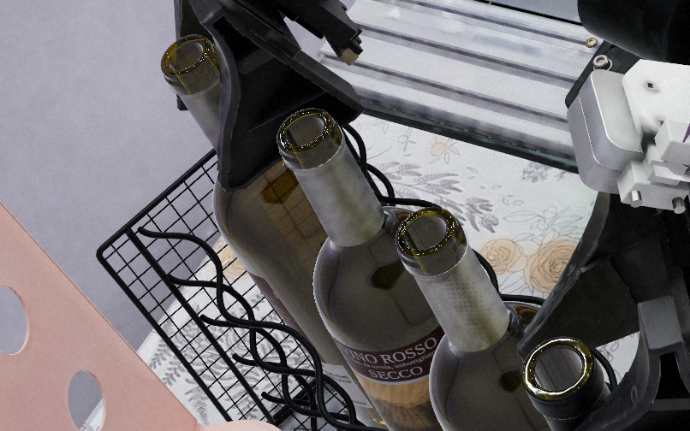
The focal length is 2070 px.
If I'm looking through this camera, how far away is the spot at pixel (497, 275)?
=> 1.23 metres
Identify whichever of the spot at pixel (423, 124) and the black wire wine rack seen at (169, 279) lies farther from the camera.
=> the spot at pixel (423, 124)
Length of the straight line joining the black wire wine rack seen at (169, 279) and the dark wine bottle seen at (564, 363)?
=> 0.35 metres
What distance is the dark wine bottle seen at (564, 363) from the camera at?
=> 0.82 metres
Tell me the distance between the camera and the spot at pixel (169, 207).
=> 1.35 metres
what is distance of the spot at pixel (62, 424) to the camera
=> 0.61 metres
The spot at pixel (206, 416) is how far from the camera?
=> 1.25 metres
